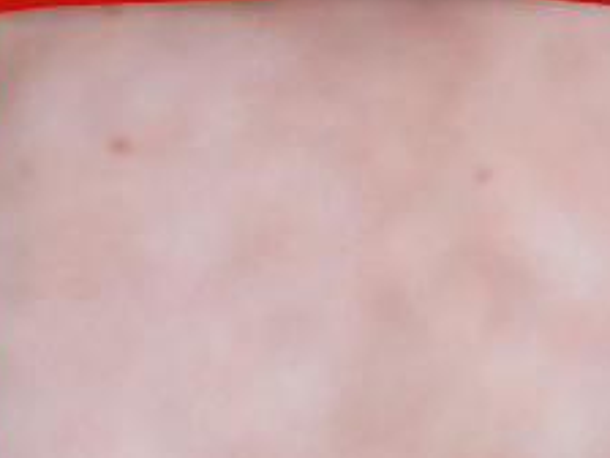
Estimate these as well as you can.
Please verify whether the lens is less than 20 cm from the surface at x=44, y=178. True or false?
true
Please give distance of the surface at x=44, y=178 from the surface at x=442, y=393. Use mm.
about 24 mm
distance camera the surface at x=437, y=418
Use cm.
about 7.3 cm
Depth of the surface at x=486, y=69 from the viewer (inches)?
about 2.9 in
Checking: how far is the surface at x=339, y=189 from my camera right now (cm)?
about 7.5 cm
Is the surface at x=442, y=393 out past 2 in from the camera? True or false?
true
